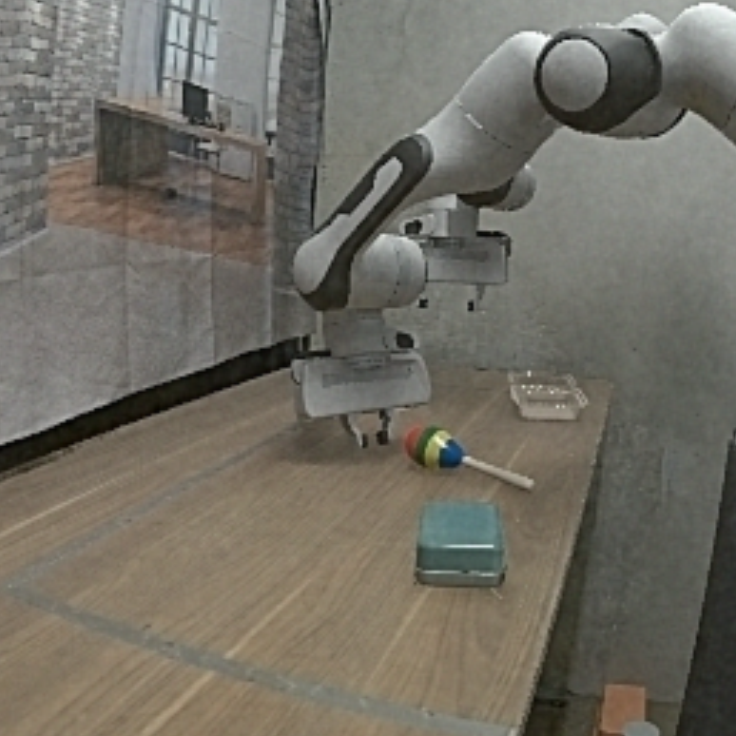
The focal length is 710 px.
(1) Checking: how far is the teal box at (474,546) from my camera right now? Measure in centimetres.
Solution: about 60 cm
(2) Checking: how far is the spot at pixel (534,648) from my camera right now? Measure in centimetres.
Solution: about 50 cm
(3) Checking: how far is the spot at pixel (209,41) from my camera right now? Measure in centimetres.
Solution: about 115 cm
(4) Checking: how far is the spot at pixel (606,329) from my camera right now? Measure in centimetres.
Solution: about 155 cm
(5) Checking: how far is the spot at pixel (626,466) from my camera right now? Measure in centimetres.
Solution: about 158 cm
